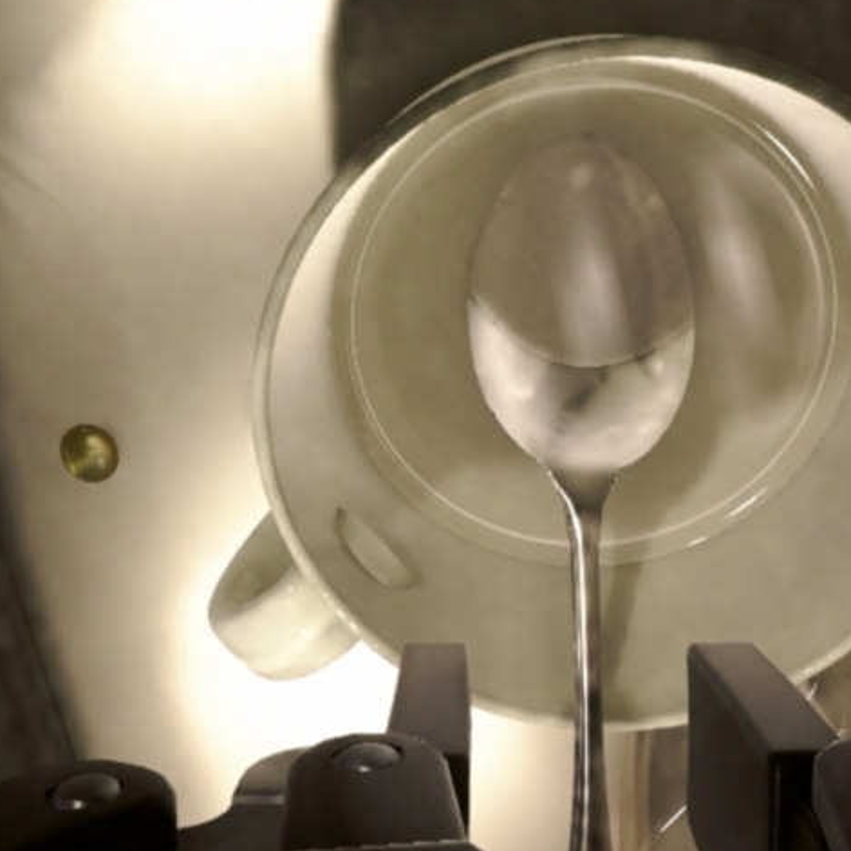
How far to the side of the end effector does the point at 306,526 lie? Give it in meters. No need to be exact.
left by 0.04 meters
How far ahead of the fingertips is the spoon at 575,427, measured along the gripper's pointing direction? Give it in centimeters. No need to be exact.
8 centimeters
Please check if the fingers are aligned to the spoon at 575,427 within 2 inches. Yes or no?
yes
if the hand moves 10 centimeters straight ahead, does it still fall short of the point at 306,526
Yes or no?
no
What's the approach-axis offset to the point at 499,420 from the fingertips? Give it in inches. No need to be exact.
3 inches
